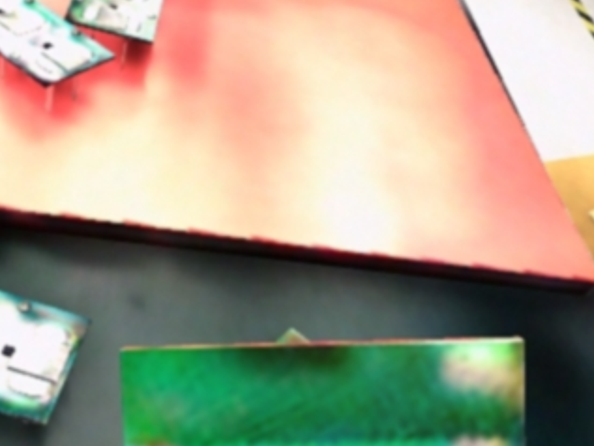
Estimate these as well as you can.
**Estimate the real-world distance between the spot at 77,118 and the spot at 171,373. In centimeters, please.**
Close to 28.2 cm.

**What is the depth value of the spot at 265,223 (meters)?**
I'd say 0.325 m.

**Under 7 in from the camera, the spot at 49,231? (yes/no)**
no

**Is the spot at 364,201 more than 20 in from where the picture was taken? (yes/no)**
no

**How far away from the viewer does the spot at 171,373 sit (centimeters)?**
7.5 cm from the camera.

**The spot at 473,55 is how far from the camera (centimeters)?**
Roughly 49.8 cm.

